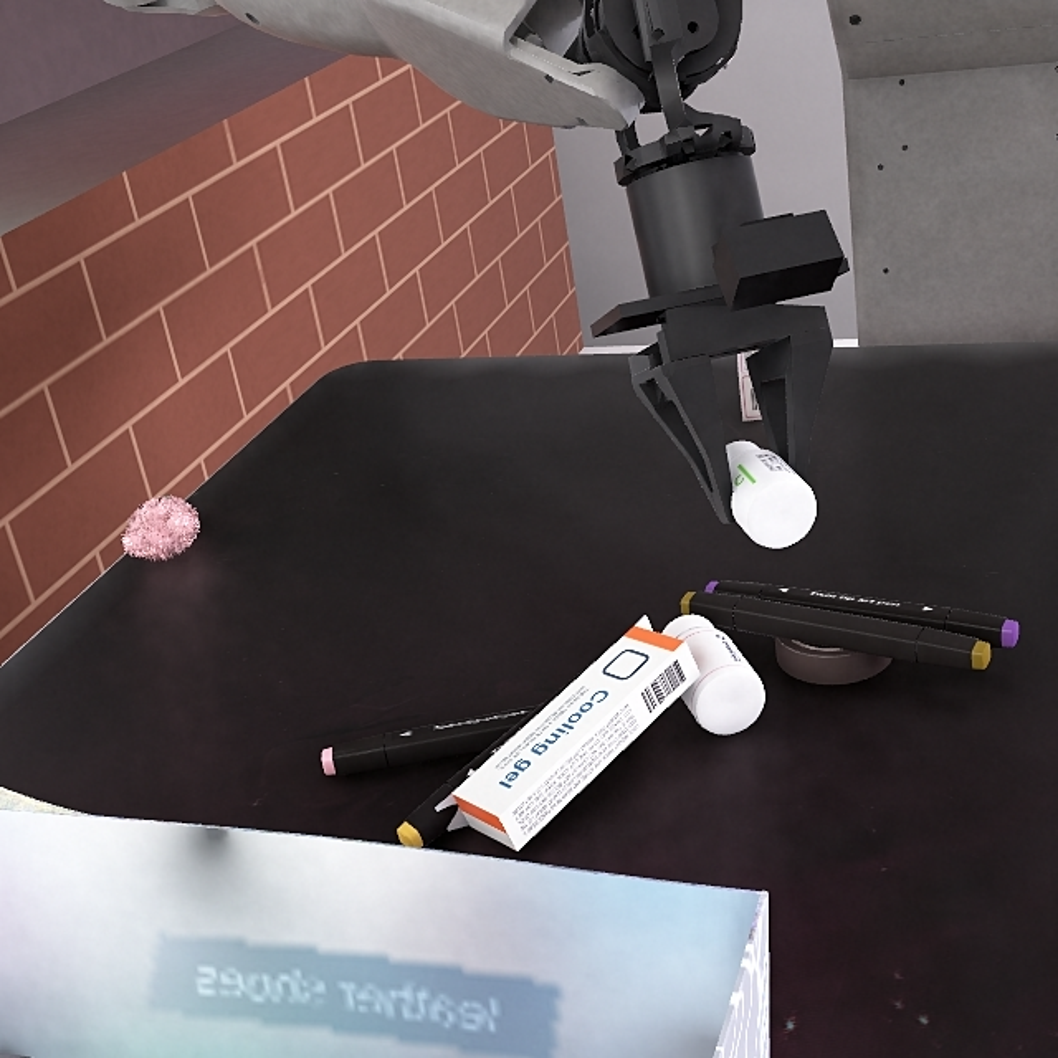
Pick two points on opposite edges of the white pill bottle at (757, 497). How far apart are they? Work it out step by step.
Actual span ≈ 3.3 cm
Edge pixels: (735, 519), (789, 466)
Apparent span = √((789 − 735)² + (519 − 466)²) = 76 px
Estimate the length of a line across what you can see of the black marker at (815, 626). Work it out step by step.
Actual span ≈ 15.1 cm
Edge pixels: (681, 604), (990, 656)
Apparent span = √((990 − 681)² + (656 − 604)²) = 313 px
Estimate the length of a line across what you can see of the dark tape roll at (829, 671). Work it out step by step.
Actual span ≈ 4.6 cm
Edge pixels: (777, 656), (874, 674)
Apparent span = √((874 − 777)² + (674 − 656)²) = 99 px
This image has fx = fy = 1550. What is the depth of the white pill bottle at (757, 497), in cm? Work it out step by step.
Depth = focal length × actual span ÷ apparent span = 1550 × 3.3 ÷ 76 = 67.3 cm
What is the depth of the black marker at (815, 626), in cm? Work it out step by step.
Depth = focal length × actual span ÷ apparent span = 1550 × 15.1 ÷ 313 = 74.8 cm
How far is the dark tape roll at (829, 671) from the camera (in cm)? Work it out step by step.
Depth = focal length × actual span ÷ apparent span = 1550 × 4.6 ÷ 99 = 72.0 cm
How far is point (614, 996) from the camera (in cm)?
48.7
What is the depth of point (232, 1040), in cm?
54.8
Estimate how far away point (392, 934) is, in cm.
51.2
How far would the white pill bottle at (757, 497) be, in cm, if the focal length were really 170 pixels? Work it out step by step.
Depth = focal length × actual span ÷ apparent span = 170 × 3.3 ÷ 76 = 7.4 cm
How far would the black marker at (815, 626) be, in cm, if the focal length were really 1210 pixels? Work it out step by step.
Depth = focal length × actual span ÷ apparent span = 1210 × 15.1 ÷ 313 = 58.4 cm
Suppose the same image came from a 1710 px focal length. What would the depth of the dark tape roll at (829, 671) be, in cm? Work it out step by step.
Depth = focal length × actual span ÷ apparent span = 1710 × 4.6 ÷ 99 = 79.5 cm
